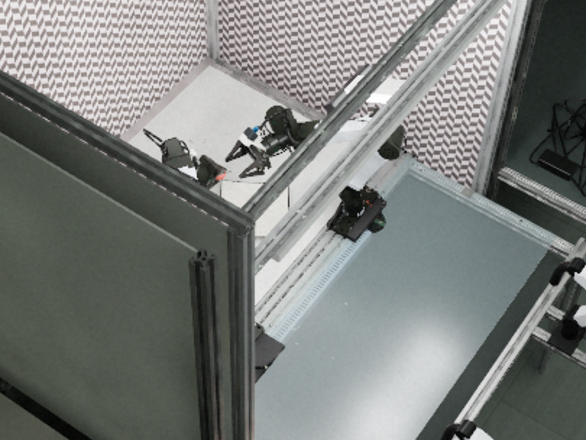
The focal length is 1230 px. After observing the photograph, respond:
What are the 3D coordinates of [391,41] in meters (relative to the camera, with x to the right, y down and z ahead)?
(0.293, -0.533, 3.643)

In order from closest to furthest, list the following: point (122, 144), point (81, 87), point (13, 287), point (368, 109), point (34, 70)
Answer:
point (122, 144), point (13, 287), point (34, 70), point (81, 87), point (368, 109)

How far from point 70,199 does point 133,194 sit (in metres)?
0.126

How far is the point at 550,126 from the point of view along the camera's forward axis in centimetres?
404.7

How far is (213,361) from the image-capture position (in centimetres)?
250.3

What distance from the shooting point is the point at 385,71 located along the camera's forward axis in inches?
100.57

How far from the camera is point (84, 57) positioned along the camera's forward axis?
3.585 meters

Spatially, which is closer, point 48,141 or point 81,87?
point 48,141

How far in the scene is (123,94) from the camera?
12.715 feet

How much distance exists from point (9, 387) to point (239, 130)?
3.752ft

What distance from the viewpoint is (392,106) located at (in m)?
2.739

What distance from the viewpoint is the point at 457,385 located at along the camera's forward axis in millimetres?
3491

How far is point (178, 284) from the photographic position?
243.3 cm

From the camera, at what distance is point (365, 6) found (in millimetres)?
3605

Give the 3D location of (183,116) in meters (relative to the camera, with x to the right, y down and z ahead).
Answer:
(-0.359, -0.338, 4.027)

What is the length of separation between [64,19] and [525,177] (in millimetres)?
1524

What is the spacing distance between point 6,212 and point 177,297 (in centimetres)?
48.1

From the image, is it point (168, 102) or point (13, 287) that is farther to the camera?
point (168, 102)

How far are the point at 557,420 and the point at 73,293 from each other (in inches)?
82.49

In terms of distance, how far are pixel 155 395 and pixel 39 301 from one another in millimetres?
355

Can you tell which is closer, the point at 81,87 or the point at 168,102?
the point at 81,87

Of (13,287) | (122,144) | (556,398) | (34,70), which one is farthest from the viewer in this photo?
(556,398)

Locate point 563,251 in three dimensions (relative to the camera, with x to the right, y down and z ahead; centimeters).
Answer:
(83.0, 9.6, 373.9)
